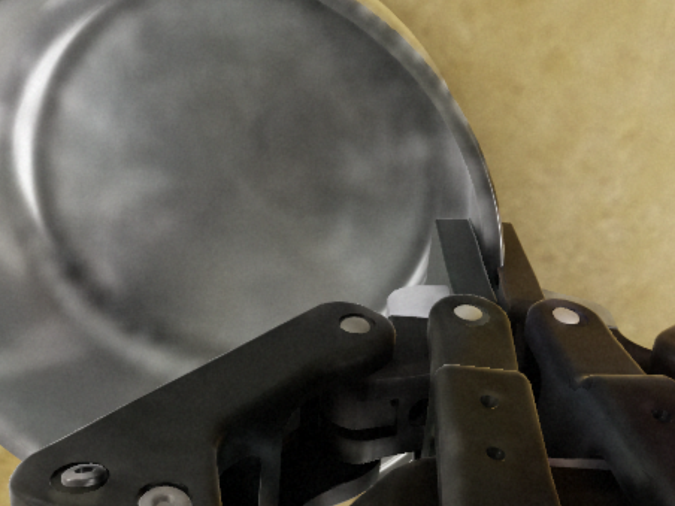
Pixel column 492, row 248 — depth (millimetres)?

146 mm

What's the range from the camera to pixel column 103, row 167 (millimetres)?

203 mm

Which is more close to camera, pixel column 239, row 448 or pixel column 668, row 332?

pixel column 239, row 448

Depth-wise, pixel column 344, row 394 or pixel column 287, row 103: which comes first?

pixel column 344, row 394

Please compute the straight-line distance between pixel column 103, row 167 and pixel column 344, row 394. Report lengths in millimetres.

110 mm

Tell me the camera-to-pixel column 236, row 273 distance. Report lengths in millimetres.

212 mm

